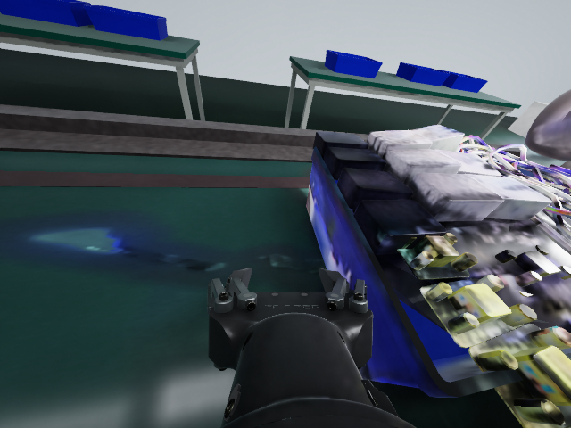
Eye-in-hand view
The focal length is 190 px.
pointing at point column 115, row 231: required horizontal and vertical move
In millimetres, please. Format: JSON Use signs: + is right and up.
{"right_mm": -227, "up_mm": 41}
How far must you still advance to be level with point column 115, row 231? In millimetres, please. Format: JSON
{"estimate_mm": 40}
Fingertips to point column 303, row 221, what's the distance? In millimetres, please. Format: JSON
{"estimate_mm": 115}
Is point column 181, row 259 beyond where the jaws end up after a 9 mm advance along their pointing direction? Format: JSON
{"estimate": true}
